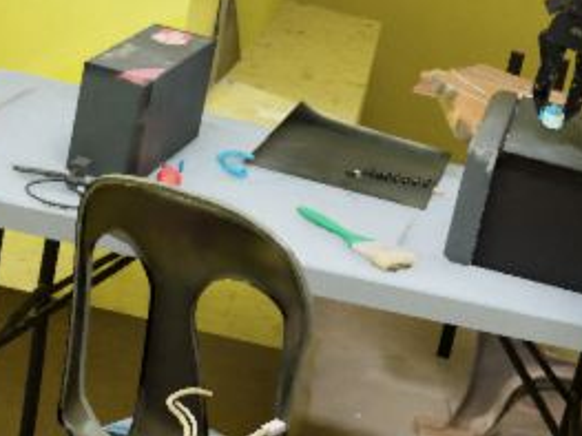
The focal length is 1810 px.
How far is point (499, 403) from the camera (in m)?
3.663
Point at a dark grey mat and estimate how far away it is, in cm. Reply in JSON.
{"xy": [319, 138], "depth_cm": 283.6}
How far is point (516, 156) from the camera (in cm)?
239.6
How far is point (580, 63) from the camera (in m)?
2.407
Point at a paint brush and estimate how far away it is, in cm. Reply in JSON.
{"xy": [379, 253], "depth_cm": 235.9}
